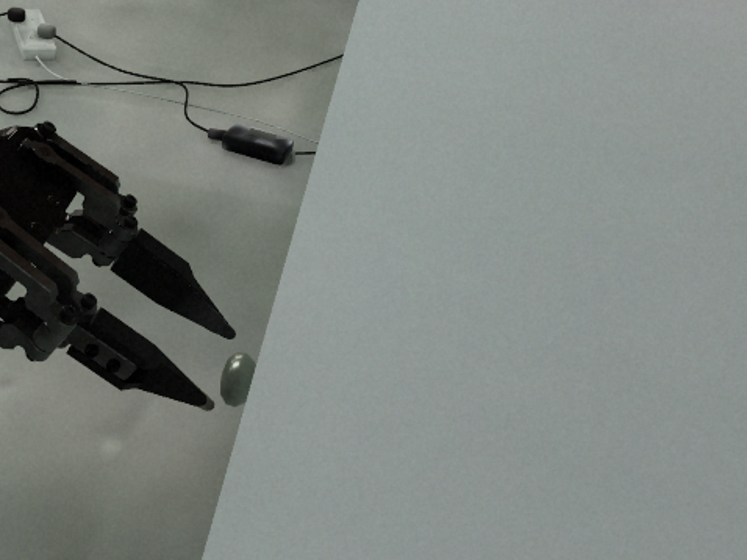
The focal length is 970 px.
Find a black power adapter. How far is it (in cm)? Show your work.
Location: (236, 140)
Edges: (208, 129), (290, 153)
Apparent span = sqrt((290 - 208)^2 + (153 - 129)^2) = 85 px
Physical span: about 17.4 cm
Depth = focal length * physical span / apparent span = 970 * 17.4 / 85 = 198.6 cm
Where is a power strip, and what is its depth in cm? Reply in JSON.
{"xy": [33, 32], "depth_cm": 218.7}
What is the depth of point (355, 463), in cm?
18.3
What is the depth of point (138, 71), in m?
2.16
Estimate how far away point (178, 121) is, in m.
1.99
